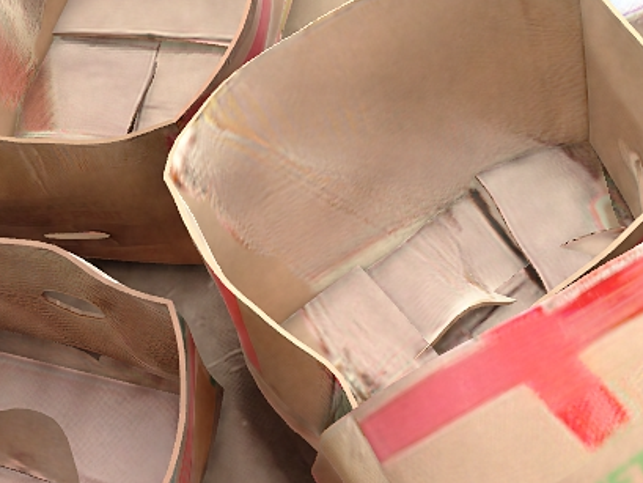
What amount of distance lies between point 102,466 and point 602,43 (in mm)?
628

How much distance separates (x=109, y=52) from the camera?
1416mm

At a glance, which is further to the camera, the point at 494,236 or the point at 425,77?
the point at 494,236

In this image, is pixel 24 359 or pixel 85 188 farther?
pixel 24 359

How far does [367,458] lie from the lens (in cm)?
84.1

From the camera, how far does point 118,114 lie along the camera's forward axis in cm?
135.5

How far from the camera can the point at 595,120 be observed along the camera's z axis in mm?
1204

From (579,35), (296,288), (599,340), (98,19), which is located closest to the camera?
(599,340)

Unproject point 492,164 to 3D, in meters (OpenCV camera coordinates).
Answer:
(0.184, -0.083, 1.248)

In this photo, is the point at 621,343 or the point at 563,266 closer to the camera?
the point at 621,343

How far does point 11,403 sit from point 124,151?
12.54 inches

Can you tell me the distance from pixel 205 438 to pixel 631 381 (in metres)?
0.461

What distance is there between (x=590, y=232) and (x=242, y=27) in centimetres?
40.1

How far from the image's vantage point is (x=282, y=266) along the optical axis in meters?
1.158

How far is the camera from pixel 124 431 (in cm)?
117.6

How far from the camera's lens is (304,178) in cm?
110.4

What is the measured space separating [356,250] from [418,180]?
0.098m

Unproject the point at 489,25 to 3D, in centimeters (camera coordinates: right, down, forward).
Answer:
(15.8, -20.2, 109.4)

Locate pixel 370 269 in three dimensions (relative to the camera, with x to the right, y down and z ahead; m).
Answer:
(0.051, 0.030, 1.230)

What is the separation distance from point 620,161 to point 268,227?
36.3 centimetres

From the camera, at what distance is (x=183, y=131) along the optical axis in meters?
1.012

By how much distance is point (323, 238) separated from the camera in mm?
1167

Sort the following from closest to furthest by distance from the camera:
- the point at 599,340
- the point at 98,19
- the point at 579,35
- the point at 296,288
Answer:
the point at 599,340
the point at 579,35
the point at 296,288
the point at 98,19
